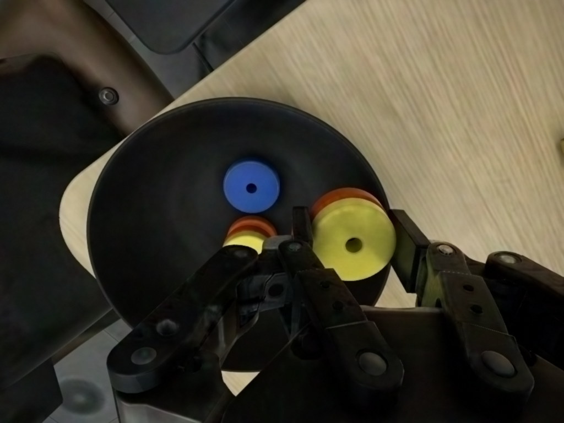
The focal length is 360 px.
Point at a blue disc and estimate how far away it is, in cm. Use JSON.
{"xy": [255, 166], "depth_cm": 23.3}
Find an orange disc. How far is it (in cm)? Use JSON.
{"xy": [256, 222], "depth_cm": 25.0}
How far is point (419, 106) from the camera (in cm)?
23.6
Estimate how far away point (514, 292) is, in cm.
11.6
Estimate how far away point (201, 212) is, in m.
0.259
